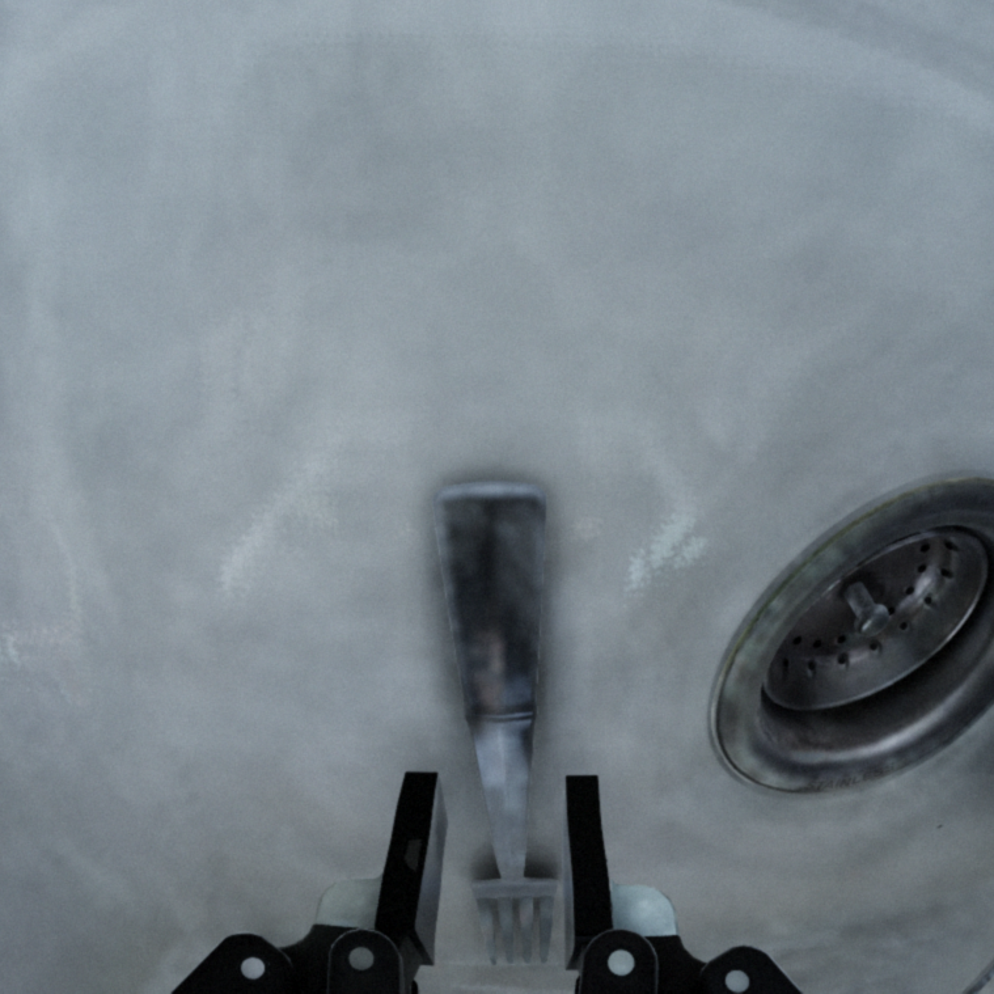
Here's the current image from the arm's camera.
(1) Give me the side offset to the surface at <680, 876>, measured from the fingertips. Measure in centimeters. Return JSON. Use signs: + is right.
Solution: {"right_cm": 5.9}
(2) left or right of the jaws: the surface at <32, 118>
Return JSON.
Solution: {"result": "left"}
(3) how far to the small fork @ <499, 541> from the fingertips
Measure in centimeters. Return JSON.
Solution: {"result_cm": 5.9}
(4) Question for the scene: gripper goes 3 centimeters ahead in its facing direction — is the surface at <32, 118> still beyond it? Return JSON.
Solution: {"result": false}
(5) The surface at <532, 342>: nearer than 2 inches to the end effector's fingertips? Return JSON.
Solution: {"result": false}
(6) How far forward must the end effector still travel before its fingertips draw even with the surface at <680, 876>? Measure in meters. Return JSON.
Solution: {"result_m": 0.018}
